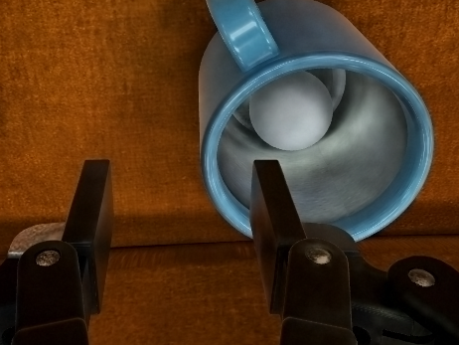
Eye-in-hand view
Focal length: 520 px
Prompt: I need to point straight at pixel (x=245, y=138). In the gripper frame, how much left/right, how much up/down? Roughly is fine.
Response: Right: 3 cm, then down: 4 cm.

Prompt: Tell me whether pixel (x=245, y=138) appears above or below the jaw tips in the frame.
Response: Above.

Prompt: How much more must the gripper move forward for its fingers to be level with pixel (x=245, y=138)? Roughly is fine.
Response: About 10 cm.

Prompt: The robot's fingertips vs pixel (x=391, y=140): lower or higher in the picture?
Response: Lower.

